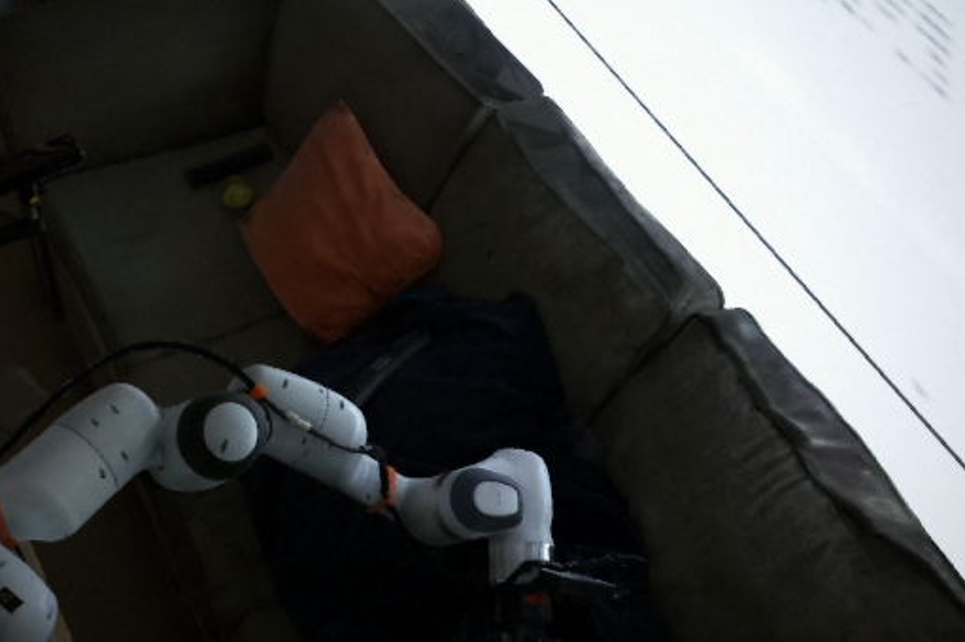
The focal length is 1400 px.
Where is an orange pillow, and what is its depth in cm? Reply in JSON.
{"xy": [331, 223], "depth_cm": 249.6}
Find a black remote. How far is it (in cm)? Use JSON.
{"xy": [252, 157], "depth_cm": 284.1}
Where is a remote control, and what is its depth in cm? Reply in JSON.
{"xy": [365, 389], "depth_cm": 219.9}
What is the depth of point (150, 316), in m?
2.608
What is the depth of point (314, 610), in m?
2.188
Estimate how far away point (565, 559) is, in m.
2.017
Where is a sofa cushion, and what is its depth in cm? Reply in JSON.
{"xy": [495, 210], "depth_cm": 236.7}
